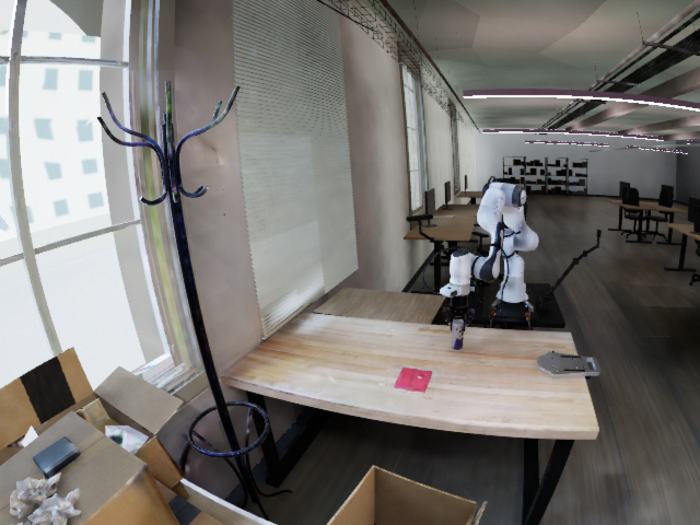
**what depth is the surface at 190,240 at
[A] 1.96 m
[B] 0.87 m
[C] 1.30 m**
C

**Of the surface at 107,381 and the flat red rectangle located at 401,384, which lies nearer to the camera?
[A] the flat red rectangle located at 401,384
[B] the surface at 107,381**
B

**What is the depth value of the coat stand located at 173,165?
[A] 0.89 m
[B] 0.53 m**
A

**Kindly provide the distance between the coat stand located at 173,165 and the flat red rectangle located at 401,384.
[A] 2.71 m
[B] 1.74 m
[C] 1.11 m
[D] 4.24 m**
C

**Tell me the distance between the camera and the surface at 501,388.
[A] 1.22 m
[B] 2.65 m**
A

**Which one is more in the foreground, the surface at 514,500 or the surface at 378,503?
[A] the surface at 378,503
[B] the surface at 514,500**
A

**please estimate depth for the surface at 162,109
[A] 1.10 m
[B] 1.67 m**
A

